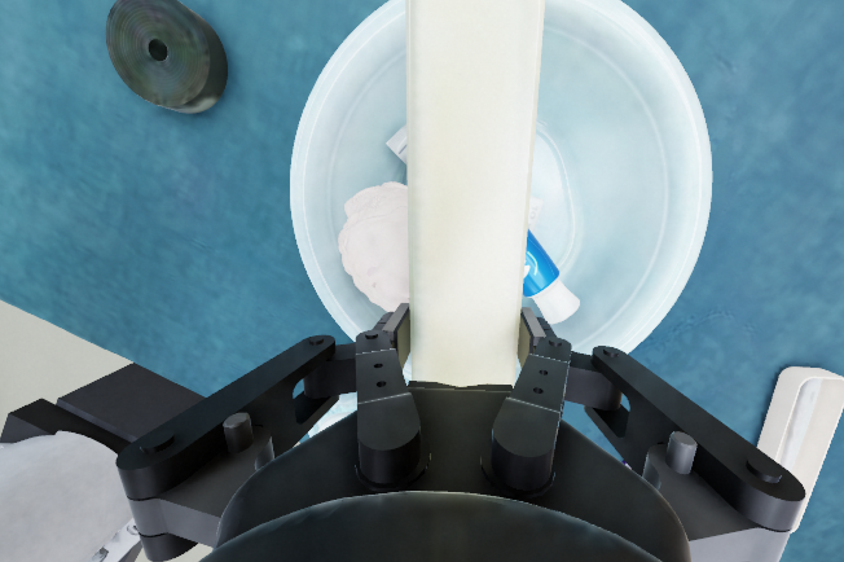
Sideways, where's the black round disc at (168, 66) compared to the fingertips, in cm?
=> I'd say 23.4 centimeters to the left.
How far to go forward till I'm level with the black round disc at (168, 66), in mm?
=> 117 millimeters along the approach axis.
